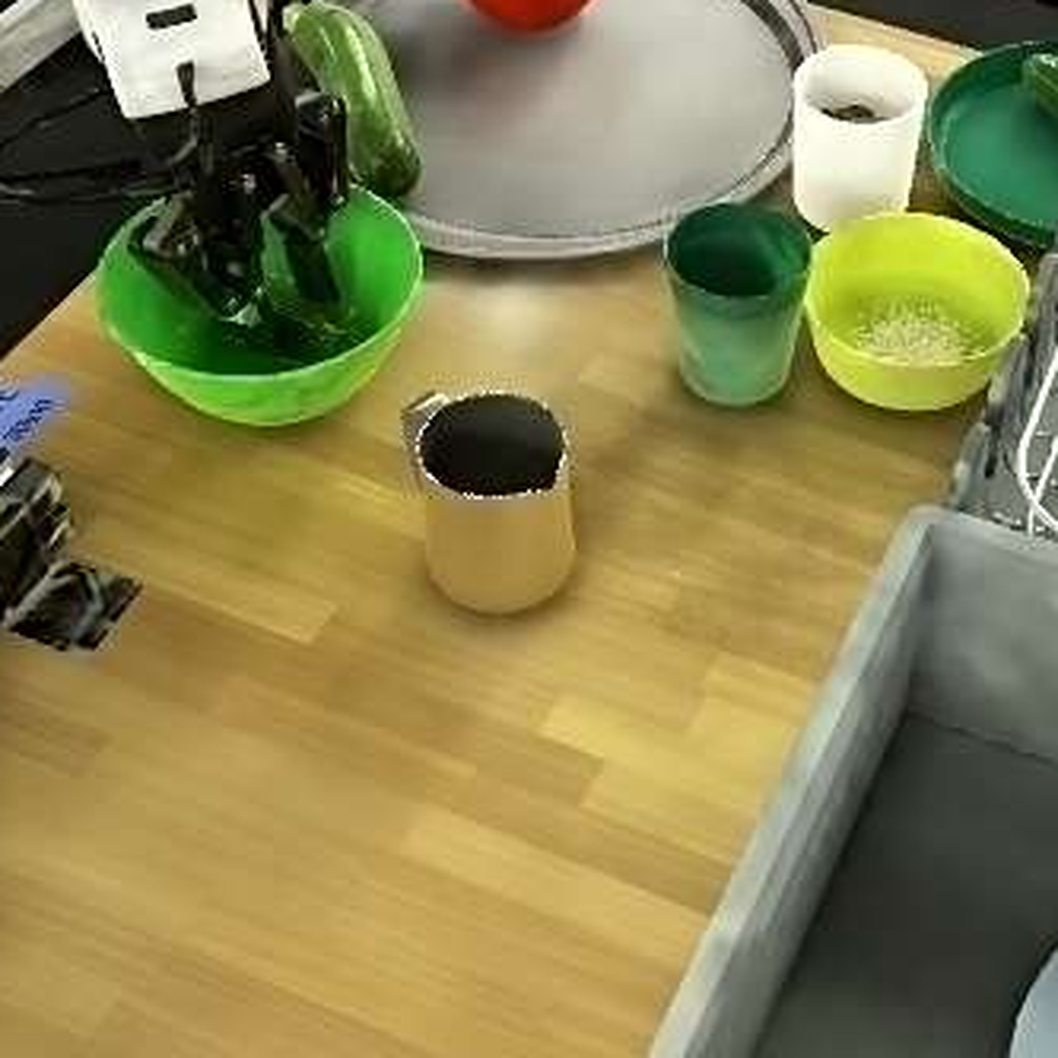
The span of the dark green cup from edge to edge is 66 millimeters.
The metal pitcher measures 68 millimeters across.
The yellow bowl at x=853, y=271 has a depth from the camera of 1129 millimeters.
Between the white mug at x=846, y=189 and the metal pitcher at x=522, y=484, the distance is 271 millimeters.
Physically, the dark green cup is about 103 millimeters in length.
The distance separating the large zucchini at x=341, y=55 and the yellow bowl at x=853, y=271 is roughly 329 millimeters.
